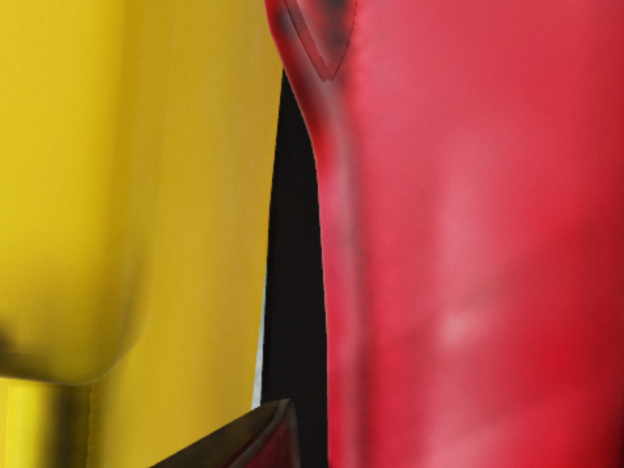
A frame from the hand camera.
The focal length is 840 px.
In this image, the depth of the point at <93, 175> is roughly 11.2 cm.
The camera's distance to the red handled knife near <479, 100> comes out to 8.1 cm.
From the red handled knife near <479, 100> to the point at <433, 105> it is 0.4 cm.
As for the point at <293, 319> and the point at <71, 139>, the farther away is the point at <293, 319>.
